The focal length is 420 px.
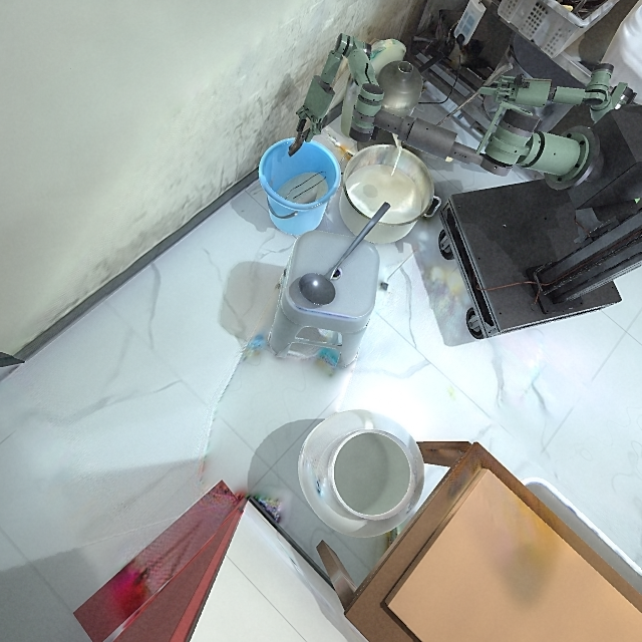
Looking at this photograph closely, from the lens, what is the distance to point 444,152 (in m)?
1.131

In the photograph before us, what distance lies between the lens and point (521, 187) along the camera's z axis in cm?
173.2

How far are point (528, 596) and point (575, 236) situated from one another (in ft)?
4.369

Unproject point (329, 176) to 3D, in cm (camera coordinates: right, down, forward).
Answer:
(3.7, -62.5, 180.6)

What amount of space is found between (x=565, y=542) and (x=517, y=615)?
0.209 metres

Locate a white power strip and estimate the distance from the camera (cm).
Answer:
(466,32), 181.7 cm

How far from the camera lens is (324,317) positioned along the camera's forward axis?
134.4 centimetres

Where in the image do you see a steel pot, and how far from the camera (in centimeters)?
[409, 165], 196.6 centimeters

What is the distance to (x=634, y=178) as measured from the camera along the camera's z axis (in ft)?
3.754

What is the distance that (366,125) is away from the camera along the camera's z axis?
1.173 meters

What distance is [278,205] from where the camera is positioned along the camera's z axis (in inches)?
68.49

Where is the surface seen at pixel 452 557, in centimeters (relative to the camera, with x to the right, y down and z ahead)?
(31.1, 55.7, 98.8)

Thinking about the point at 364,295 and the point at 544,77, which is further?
the point at 544,77

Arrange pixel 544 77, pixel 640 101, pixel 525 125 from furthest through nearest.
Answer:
1. pixel 544 77
2. pixel 640 101
3. pixel 525 125

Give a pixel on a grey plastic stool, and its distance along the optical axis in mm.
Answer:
(344,307), 1338 mm

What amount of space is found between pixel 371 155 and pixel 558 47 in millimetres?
804

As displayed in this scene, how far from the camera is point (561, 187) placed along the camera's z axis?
3.836 feet

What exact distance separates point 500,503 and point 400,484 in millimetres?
543

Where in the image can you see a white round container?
(365,463)

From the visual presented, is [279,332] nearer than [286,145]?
Yes

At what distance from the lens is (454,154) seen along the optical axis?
1.139 metres
